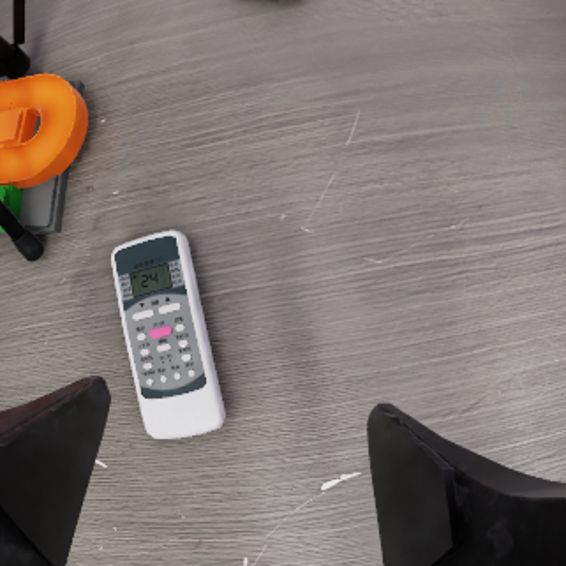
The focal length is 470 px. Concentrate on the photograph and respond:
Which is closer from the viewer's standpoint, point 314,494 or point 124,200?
point 314,494

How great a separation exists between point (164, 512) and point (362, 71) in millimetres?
348

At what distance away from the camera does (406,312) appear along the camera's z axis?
0.29 m

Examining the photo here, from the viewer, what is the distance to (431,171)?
304 millimetres

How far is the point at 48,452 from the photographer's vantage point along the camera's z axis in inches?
3.74

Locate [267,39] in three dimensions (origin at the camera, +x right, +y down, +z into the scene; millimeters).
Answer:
(-11, -189, 329)

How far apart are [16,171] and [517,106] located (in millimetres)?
388

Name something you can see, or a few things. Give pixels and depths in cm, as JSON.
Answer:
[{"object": "white remote control", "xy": [180, 374], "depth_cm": 28.7}, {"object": "grey plate", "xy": [39, 219], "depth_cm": 31.2}]

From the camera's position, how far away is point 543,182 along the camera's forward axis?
0.30 meters

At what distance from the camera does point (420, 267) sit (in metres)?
0.30

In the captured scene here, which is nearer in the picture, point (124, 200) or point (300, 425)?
point (300, 425)

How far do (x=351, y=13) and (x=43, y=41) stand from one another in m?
0.28

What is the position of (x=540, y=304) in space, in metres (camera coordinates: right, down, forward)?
(0.176, 0.014, 0.286)

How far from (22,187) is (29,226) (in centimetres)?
3.3

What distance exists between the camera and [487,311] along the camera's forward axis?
0.29 m

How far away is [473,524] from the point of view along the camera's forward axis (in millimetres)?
74

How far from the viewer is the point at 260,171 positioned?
12.42 inches
